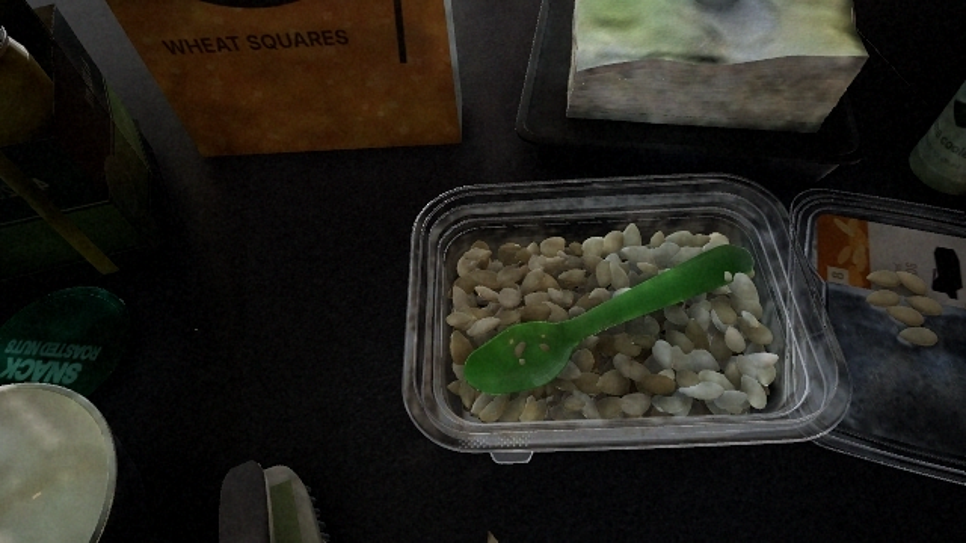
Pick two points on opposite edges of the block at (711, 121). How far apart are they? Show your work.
Real size ≈ 15.6 cm
Endpoints: (566, 113), (819, 127)
Apparent size = √((819 − 566)² + (127 − 113)²) = 253 px
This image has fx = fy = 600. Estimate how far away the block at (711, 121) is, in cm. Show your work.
Depth = focal length × real size / apparent size = 600 × 15.6 / 253 = 37.0 cm
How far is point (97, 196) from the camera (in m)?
0.323
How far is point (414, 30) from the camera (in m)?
0.354
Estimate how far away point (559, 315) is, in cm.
29.6
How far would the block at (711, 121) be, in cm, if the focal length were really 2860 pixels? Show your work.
Depth = focal length × real size / apparent size = 2860 × 15.6 / 253 = 176.3 cm
